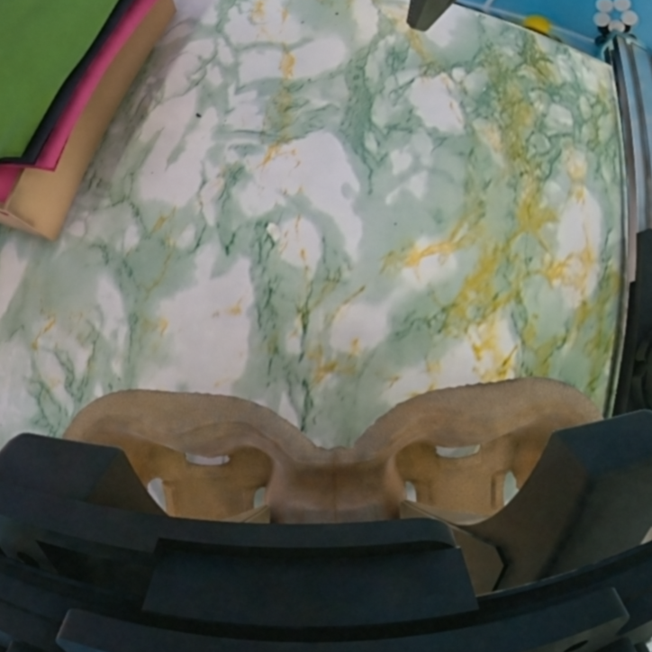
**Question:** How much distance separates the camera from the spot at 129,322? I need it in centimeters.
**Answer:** about 22 cm

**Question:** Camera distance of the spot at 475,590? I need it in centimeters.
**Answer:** about 7 cm

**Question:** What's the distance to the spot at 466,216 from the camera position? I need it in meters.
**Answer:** about 0.23 m

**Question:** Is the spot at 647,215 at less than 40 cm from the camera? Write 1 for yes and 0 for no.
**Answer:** 1

